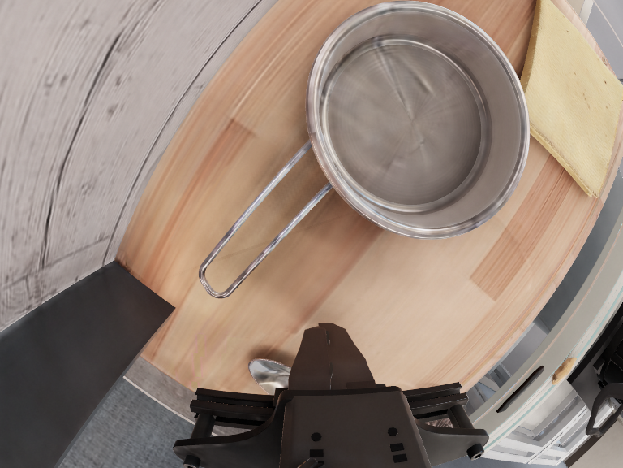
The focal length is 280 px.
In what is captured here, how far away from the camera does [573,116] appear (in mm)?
106

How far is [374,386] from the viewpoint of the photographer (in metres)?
0.081

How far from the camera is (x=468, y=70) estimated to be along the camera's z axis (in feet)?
0.349

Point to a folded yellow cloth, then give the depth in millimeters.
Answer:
[566,111], 106 millimeters

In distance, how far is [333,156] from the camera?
0.121m

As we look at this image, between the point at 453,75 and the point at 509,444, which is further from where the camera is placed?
the point at 509,444

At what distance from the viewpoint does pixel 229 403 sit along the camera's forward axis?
0.084m

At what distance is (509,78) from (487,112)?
0.027 m

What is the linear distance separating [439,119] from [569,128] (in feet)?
0.309

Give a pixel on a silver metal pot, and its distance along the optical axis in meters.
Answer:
[437,83], 0.112 meters

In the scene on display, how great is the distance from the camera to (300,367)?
0.090 m

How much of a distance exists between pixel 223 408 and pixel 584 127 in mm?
241

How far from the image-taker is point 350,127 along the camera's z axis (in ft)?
0.387

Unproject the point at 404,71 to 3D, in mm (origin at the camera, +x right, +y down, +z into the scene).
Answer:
(43, -76, 111)

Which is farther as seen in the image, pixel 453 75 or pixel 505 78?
pixel 453 75

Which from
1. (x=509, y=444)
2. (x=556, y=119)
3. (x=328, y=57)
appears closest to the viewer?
(x=328, y=57)

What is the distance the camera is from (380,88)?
113 millimetres

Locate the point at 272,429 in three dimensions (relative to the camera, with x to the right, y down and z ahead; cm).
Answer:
(-0.9, 4.7, 5.5)

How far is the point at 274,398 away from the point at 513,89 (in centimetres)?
15.4
